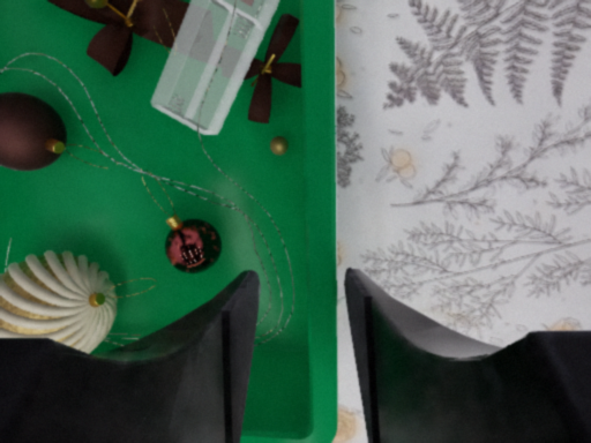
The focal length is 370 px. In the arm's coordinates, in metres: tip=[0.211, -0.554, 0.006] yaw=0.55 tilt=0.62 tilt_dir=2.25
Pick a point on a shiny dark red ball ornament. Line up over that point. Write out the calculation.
Shiny dark red ball ornament: pixel (194, 250)
Spot straight below the gripper: (307, 246)
Offset right in the image ≈ -0.059 m
Offset up in the image ≈ -0.006 m
Image right, in the arm's axes = (cos(yaw), sin(yaw)) = (cos(0.55), sin(0.55)) = (0.853, 0.523)
Image up, in the arm's axes = (-sin(yaw), cos(yaw)) = (-0.523, 0.853)
Move = offset right × image right + offset up × image up = -0.059 × (0.853, 0.523) + (-0.006) × (-0.523, 0.853) = (-0.047, -0.036) m
Target = tip + move = (0.211, -0.554) + (-0.047, -0.036) = (0.164, -0.590) m
Length of the move = √((-0.047)² + (-0.036)²) = 0.059 m
Lined up before moving (within 0.02 m)? 0.059 ≥ 0.02, so no
